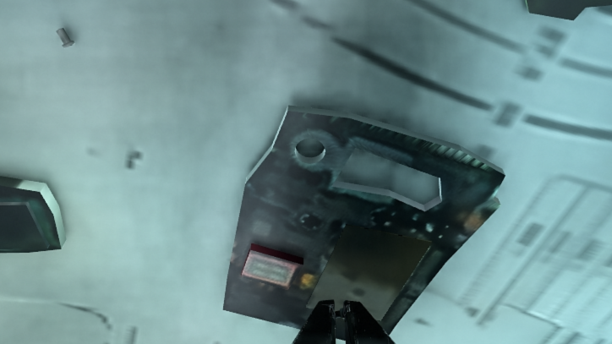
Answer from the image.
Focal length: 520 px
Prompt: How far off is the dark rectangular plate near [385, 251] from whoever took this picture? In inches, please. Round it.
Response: 5

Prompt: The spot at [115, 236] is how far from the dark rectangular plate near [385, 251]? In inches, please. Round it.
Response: 3

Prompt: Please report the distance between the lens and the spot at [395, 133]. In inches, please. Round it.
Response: 4

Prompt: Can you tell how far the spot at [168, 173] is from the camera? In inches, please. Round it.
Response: 5

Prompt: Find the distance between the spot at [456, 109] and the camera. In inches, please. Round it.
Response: 4

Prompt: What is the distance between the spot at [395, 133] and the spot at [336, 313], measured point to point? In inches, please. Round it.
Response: 2

